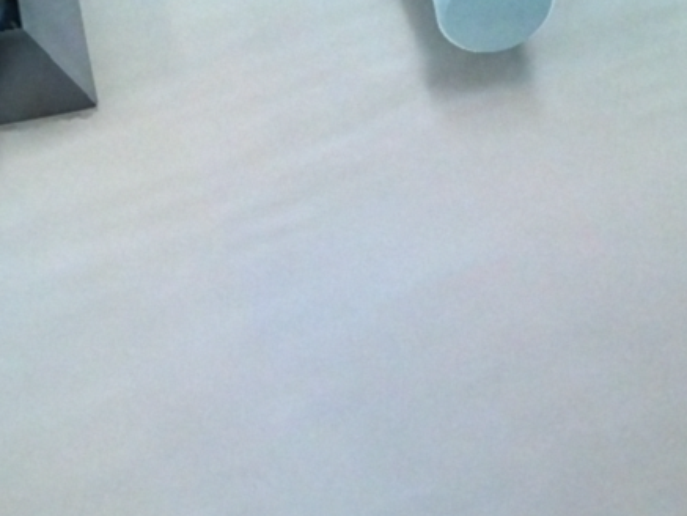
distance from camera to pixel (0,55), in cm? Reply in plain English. 18.6 cm.
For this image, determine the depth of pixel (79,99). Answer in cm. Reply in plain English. That's 19.8 cm.
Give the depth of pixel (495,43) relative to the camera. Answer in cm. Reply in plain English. Maybe 18.9 cm.
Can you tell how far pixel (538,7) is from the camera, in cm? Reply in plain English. About 18.2 cm.
